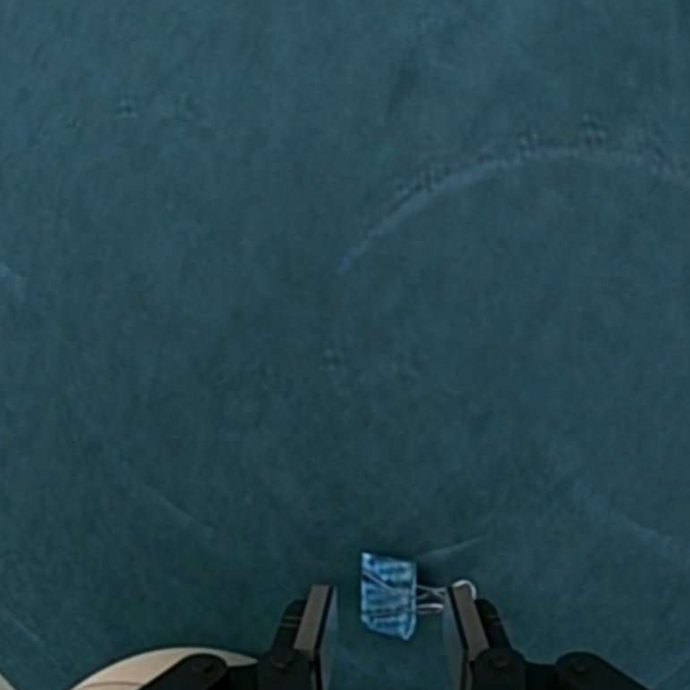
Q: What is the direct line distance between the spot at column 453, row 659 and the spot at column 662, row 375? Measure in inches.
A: 4.5 inches
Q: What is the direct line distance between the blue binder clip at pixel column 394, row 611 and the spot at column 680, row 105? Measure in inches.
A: 8.1 inches
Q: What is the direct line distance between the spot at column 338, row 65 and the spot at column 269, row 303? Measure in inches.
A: 3.3 inches
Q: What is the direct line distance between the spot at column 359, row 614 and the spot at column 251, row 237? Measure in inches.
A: 5.5 inches
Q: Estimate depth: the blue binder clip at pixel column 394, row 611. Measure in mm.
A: 169 millimeters
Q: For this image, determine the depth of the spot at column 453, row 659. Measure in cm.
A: 13.3 centimeters
